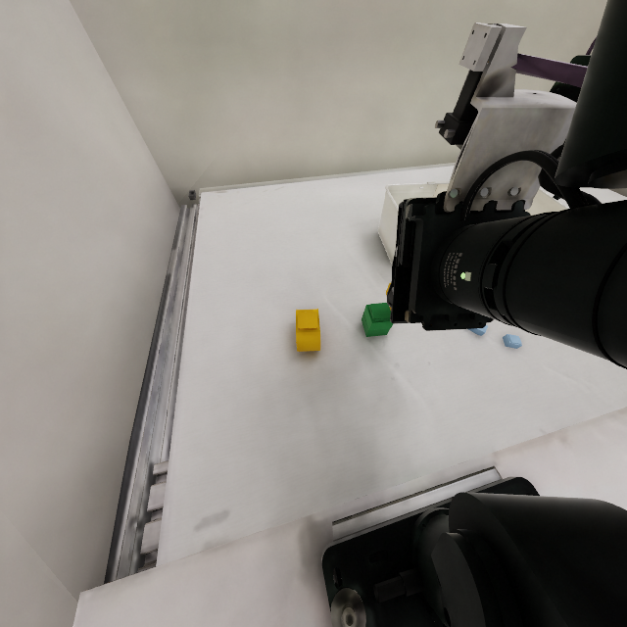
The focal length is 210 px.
Check whether the distance from the camera to the spot at x=212, y=221 exceeds 300 millimeters. yes
Check whether the distance from the camera to the spot at x=74, y=461 exceeds 400 millimeters. no
Check whether the distance from the camera to the spot at x=406, y=481 exceeds 100 millimeters. yes
Check whether the distance from the camera to the spot at x=413, y=506 exceeds 88 millimeters. yes
Check whether the distance from the camera to the spot at x=40, y=470 exceeds 400 millimeters. no
Check whether the distance from the camera to the spot at x=276, y=194 exceeds 900 millimeters. no
